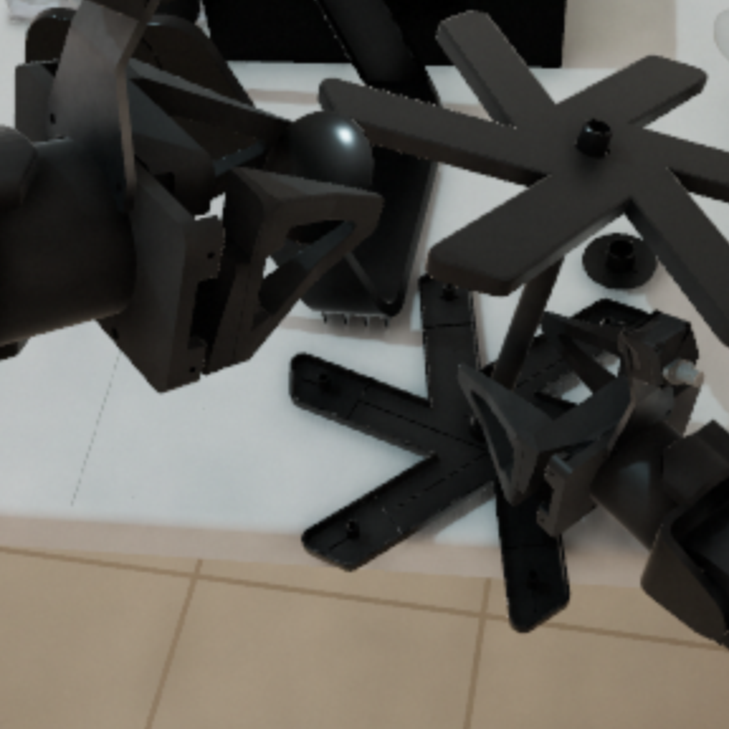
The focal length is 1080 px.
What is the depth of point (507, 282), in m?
0.435
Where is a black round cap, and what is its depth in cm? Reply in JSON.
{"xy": [631, 254], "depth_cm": 71.8}
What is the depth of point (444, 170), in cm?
79.6
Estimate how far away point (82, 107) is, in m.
0.317
